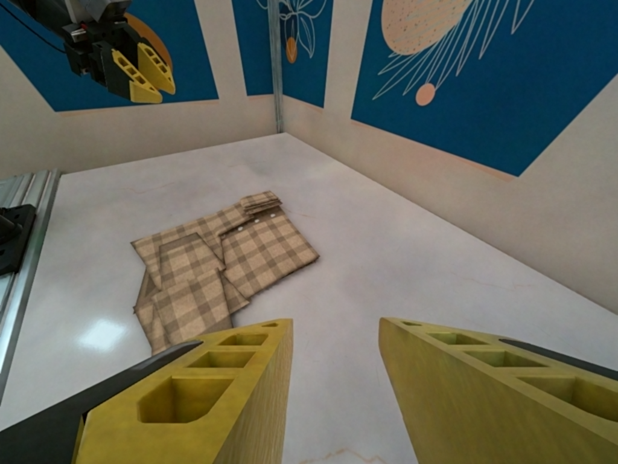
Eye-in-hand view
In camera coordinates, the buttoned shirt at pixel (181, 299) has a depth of 26 cm.
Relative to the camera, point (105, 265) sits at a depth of 31 cm.
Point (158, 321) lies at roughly 24 cm from the camera.
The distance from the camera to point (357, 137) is 56 cm.
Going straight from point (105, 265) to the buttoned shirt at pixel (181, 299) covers 18 cm.
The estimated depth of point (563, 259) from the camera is 33 cm.
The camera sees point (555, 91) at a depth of 27 cm.
